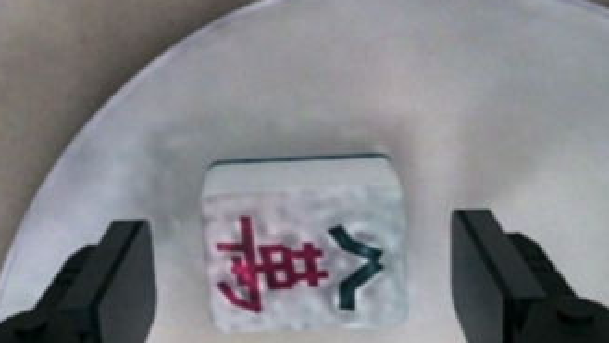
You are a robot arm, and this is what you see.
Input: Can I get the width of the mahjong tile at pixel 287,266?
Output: It's about 4.2 centimetres across.
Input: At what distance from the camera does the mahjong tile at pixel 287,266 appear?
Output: 15.1 centimetres or so.
